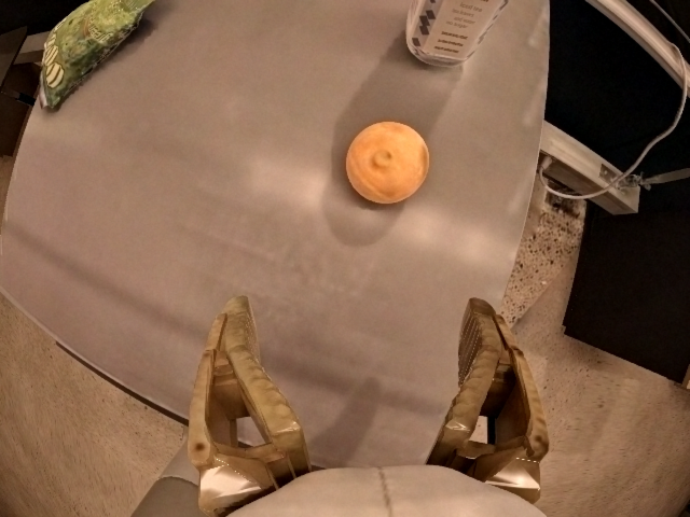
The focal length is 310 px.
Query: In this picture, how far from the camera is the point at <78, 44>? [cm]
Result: The camera is 19.2 centimetres from the point at <78, 44>.
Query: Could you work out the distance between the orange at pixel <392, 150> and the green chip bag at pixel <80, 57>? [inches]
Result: ~14.0 inches
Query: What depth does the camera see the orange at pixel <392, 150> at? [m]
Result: It's roughly 0.179 metres from the lens.
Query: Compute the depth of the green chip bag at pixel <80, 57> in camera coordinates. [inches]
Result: 7.9 inches.
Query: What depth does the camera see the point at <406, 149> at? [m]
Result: It's about 0.179 metres away.
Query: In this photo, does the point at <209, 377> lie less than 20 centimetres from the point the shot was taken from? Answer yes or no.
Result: yes
